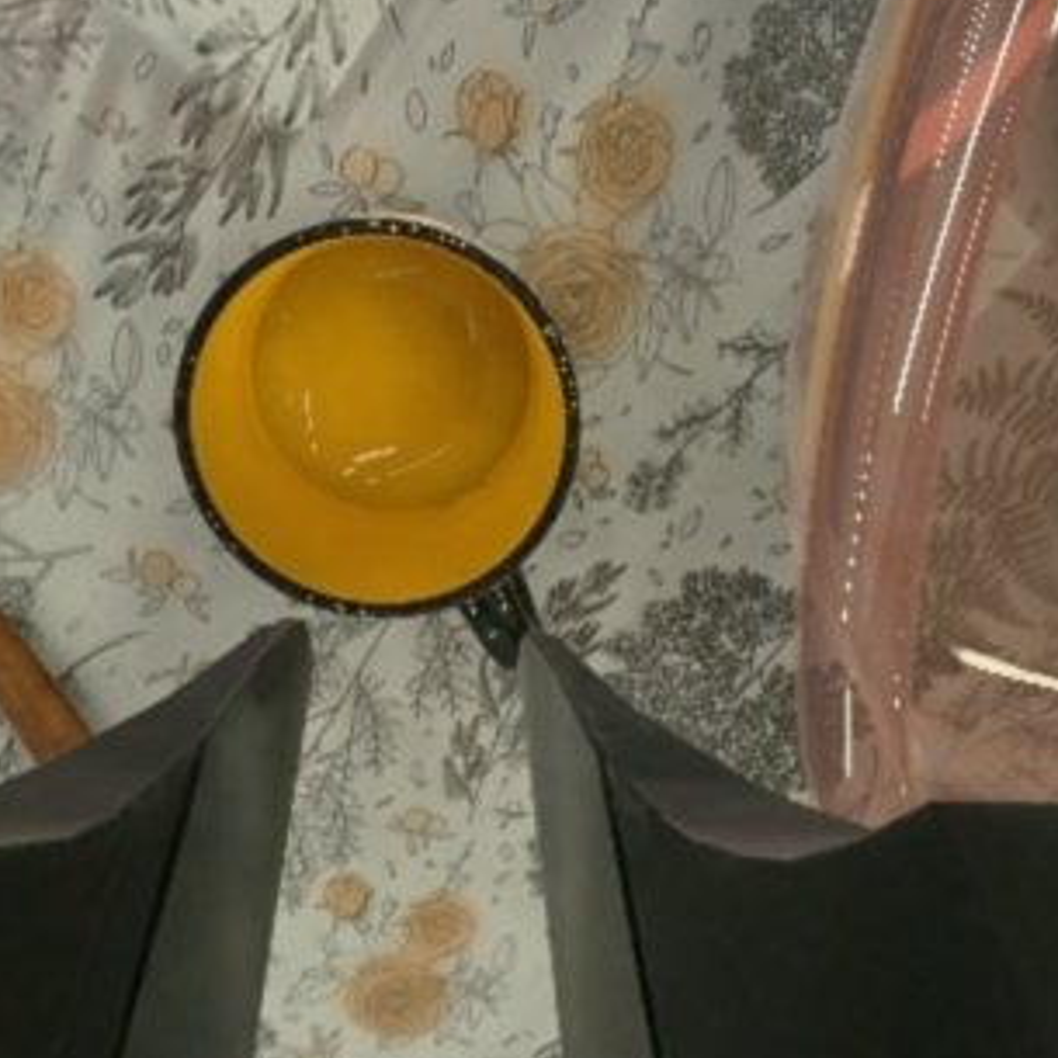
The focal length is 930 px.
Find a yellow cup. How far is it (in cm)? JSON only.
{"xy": [397, 473], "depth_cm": 28.6}
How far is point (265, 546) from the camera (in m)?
0.220
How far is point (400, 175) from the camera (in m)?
0.261
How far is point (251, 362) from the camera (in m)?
0.262
